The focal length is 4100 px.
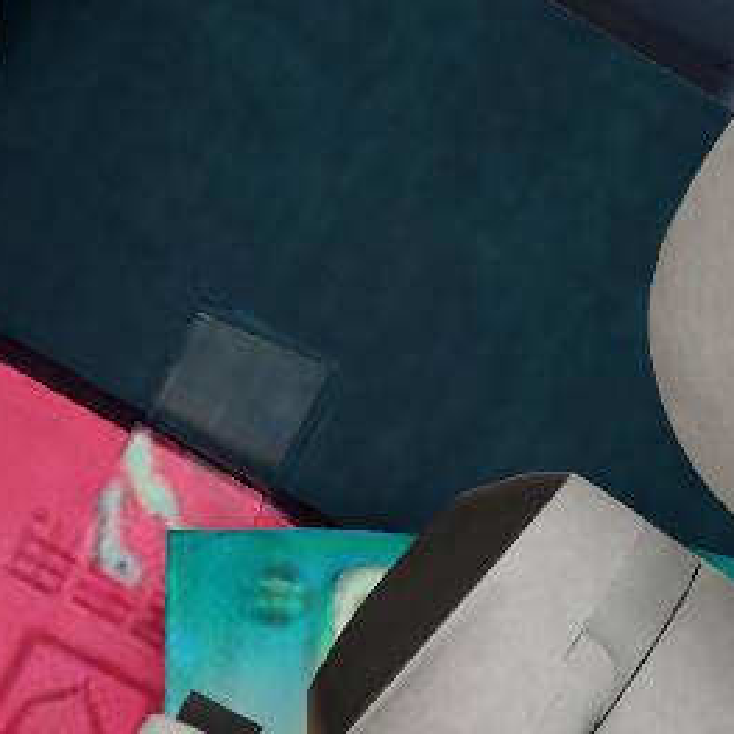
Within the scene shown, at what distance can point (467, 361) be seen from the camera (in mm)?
1479

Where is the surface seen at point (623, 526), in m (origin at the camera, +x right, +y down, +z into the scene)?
(0.072, 0.045, 1.156)

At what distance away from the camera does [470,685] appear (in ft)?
3.651

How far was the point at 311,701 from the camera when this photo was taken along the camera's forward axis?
1161 millimetres

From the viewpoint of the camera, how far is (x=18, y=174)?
1.473m

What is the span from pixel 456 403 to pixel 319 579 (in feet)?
0.332

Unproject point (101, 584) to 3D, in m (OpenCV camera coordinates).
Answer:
(-0.094, 0.077, 1.444)

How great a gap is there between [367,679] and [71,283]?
0.366m

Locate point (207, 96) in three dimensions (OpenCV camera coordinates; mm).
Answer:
(-58, -98, 1487)

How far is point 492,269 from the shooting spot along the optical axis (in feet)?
4.876

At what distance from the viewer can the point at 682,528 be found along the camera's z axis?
147.6cm

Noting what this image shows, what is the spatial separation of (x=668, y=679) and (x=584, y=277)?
14.86 inches

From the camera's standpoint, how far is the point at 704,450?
38.27 inches

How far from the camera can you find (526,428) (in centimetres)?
147.6

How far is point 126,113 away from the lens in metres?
1.482
